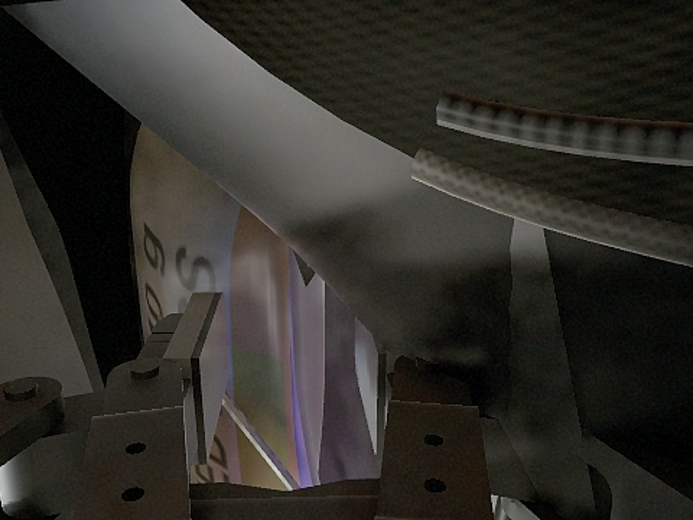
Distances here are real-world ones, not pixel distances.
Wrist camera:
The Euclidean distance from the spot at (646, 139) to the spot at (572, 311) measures 1 in.
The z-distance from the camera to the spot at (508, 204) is 3 in.
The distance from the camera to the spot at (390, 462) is 3 in.
